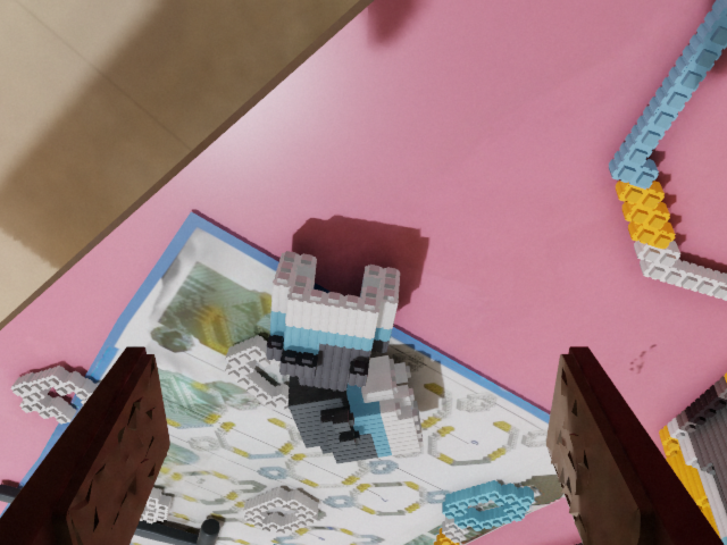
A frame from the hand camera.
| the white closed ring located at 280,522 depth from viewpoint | 13.5 inches |
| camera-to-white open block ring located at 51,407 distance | 11.3 inches |
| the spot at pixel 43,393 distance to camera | 11.1 inches |
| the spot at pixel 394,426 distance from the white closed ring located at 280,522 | 5.6 inches |
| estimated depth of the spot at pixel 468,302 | 8.9 inches |
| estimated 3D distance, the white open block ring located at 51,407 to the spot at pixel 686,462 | 10.7 inches |
